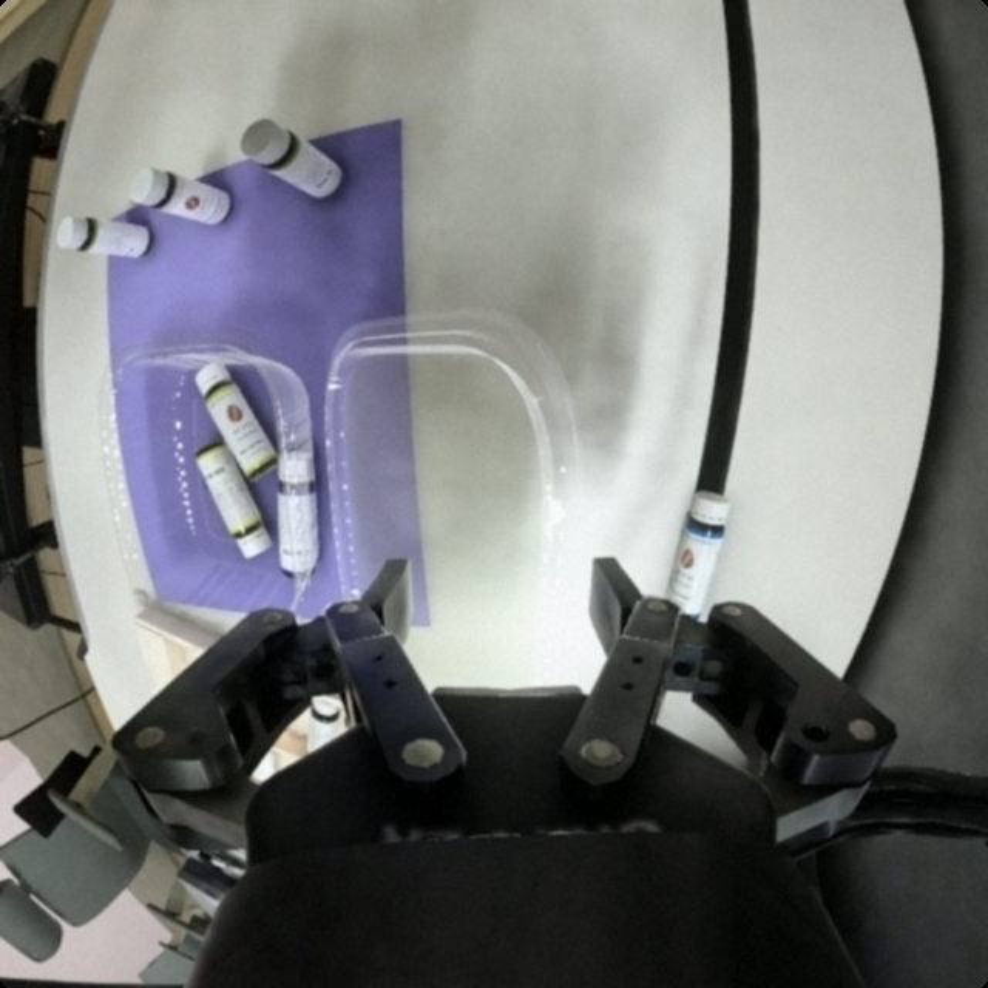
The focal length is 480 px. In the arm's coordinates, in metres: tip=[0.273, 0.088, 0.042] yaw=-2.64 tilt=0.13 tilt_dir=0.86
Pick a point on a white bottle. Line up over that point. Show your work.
White bottle: at (300, 165)
Going straight down, the gripper lands at: (524, 486)
Offset right in the image ≈ -0.109 m
Offset up in the image ≈ 0.180 m
Image right, in the arm's axes = (cos(yaw), sin(yaw)) = (cos(-2.64), sin(-2.64)) = (-0.877, -0.481)
Image up, in the arm's axes = (-sin(yaw), cos(yaw)) = (0.481, -0.877)
Move = offset right * image right + offset up * image up = -0.109 * (-0.877, -0.481) + 0.180 * (0.481, -0.877) = (0.182, -0.105) m
New position = tip + move = (0.273, 0.088) + (0.182, -0.105) = (0.455, -0.017) m
Distance to move = sqrt(0.182^2 + (-0.105)^2) = 0.210 m
Lined up before the move (within 0.02 m)? 0.210 >= 0.02, so no
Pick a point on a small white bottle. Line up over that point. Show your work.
Small white bottle: at (686, 588)
Going straight down, the gripper lands at: (524, 486)
Offset right in the image ≈ 0.099 m
Offset up in the image ≈ -0.054 m
Image right, in the arm's axes = (cos(yaw), sin(yaw)) = (cos(-2.64), sin(-2.64)) = (-0.877, -0.481)
Image up, in the arm's axes = (-sin(yaw), cos(yaw)) = (0.481, -0.877)
Move = offset right * image right + offset up * image up = 0.099 * (-0.877, -0.481) + (-0.054) * (0.481, -0.877) = (-0.113, 0.000) m
New position = tip + move = (0.273, 0.088) + (-0.113, 0.000) = (0.160, 0.088) m
Distance to move = sqrt((-0.113)^2 + 0.000^2) = 0.113 m
Lined up before the move (within 0.02 m)? 0.113 >= 0.02, so no
